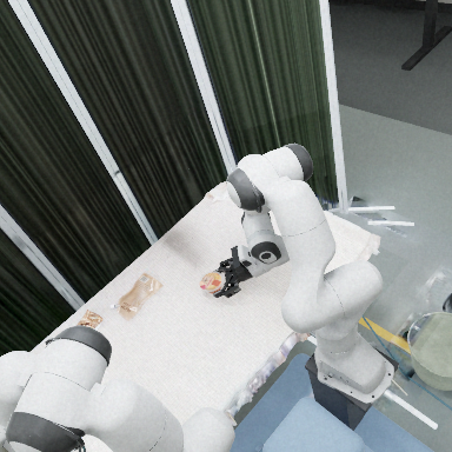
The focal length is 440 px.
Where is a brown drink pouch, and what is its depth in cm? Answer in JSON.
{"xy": [150, 283], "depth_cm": 165.7}
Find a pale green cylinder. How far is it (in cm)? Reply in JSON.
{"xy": [445, 365], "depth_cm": 173.5}
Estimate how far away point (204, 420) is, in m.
0.892
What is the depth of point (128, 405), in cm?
69.8
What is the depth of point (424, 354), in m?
1.783
